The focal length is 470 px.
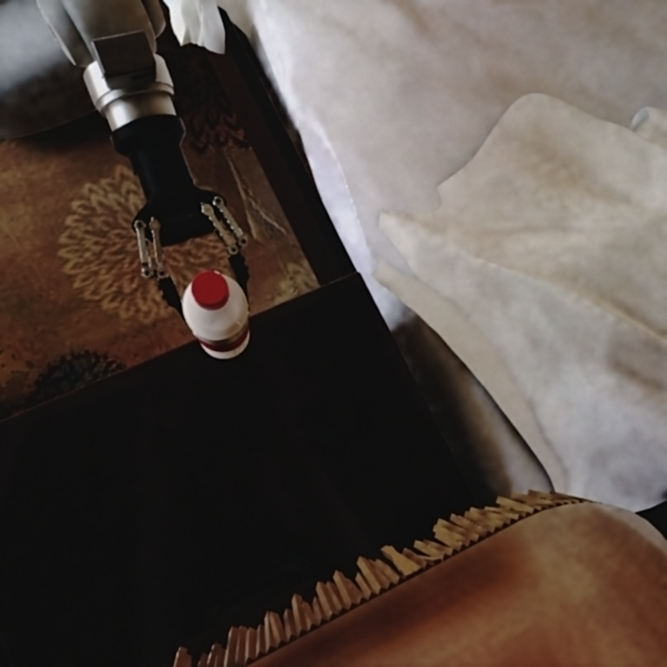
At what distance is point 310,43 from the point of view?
32.08 inches

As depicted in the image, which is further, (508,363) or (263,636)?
(508,363)

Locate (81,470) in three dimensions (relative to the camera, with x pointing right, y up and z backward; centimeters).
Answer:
(-31.1, -16.9, -58.0)

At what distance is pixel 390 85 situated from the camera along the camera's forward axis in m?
0.803

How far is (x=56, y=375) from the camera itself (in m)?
1.142

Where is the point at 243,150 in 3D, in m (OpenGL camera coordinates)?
(-0.260, 0.529, -1.360)

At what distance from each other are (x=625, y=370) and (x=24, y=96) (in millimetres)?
1323

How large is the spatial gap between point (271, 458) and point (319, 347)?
164 millimetres

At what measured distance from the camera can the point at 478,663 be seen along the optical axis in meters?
0.150

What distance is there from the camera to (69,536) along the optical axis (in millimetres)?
563

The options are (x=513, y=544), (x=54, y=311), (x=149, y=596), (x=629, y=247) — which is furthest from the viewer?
(x=54, y=311)

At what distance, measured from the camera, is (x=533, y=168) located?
78.2 cm

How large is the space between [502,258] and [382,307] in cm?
27.4

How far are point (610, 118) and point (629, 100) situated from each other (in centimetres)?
6.3

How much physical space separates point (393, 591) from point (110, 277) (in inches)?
47.85

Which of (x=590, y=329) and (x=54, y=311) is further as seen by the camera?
(x=54, y=311)

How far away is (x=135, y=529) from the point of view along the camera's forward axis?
57.7 centimetres

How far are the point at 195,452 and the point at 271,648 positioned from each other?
0.455m

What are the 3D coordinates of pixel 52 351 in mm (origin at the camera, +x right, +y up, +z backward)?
(-689, -44, -1153)

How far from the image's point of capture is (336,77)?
2.643 feet

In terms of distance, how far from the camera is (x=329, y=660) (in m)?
0.167

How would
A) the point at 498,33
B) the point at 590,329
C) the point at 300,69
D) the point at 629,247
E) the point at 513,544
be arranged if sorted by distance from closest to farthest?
the point at 513,544 → the point at 590,329 → the point at 629,247 → the point at 300,69 → the point at 498,33
